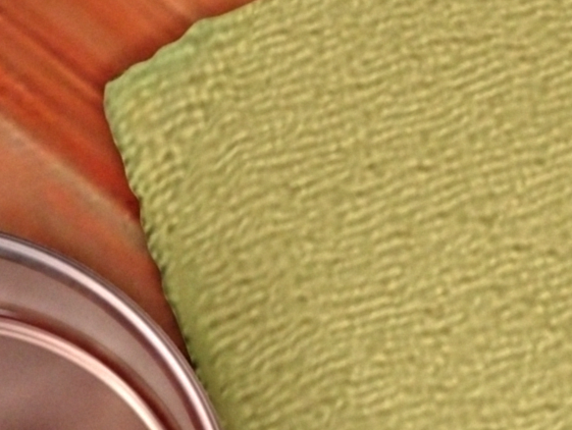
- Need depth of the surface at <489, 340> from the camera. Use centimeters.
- 42.6 cm
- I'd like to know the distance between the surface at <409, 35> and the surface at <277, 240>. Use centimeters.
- 3.8 cm
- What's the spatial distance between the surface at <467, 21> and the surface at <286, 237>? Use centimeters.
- 4.3 cm
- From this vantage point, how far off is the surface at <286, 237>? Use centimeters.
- 43.3 cm
